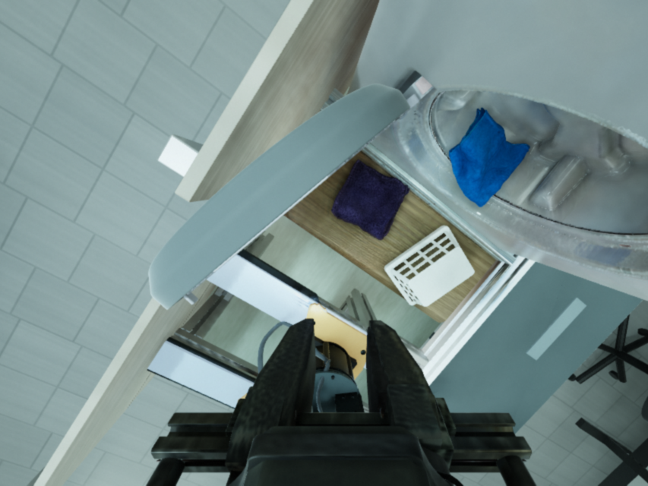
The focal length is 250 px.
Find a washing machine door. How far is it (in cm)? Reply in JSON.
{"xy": [254, 200], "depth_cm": 10.4}
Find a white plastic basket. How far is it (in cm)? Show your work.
Pixel: (449, 266)
Opposite edges: (399, 290), (461, 247)
Size in pixels = sqrt((461 - 399)^2 + (290 - 247)^2) = 75 px
Physical size: about 14.0 cm
Depth = focal length * physical size / size in pixels = 250 * 14.0 / 75 = 46.7 cm
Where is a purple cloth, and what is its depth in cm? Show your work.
Pixel: (376, 213)
Opposite edges: (342, 186), (396, 213)
Size in pixels = sqrt((396 - 342)^2 + (213 - 186)^2) = 60 px
Physical size: about 10.8 cm
Depth = focal length * physical size / size in pixels = 250 * 10.8 / 60 = 45.0 cm
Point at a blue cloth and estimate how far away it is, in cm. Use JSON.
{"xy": [479, 153], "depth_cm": 31.0}
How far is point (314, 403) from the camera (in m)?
0.320
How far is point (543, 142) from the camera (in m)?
0.330
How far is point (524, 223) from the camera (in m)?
0.341
